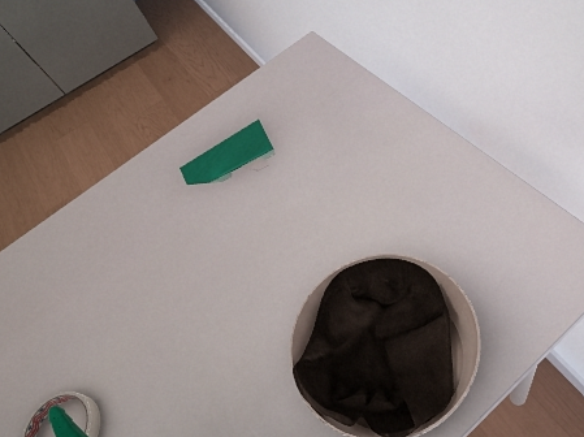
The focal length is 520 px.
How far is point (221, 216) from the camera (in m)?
0.76
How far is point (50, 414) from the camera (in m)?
0.45
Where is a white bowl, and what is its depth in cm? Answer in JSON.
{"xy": [463, 340], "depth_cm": 58.7}
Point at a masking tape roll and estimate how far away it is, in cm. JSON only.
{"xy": [90, 407], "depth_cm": 62.5}
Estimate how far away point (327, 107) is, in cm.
83.5
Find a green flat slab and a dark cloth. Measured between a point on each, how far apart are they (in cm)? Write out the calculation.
Green flat slab: at (247, 145), depth ≈ 82.2 cm
Dark cloth: at (379, 312), depth ≈ 61.9 cm
Gap across the image ≈ 30.7 cm
Depth gap = 82.2 - 61.9 = 20.3 cm
Distance = √(gap across the image² + depth gap²) = √(30.7² + 20.3²) = 36.8 cm
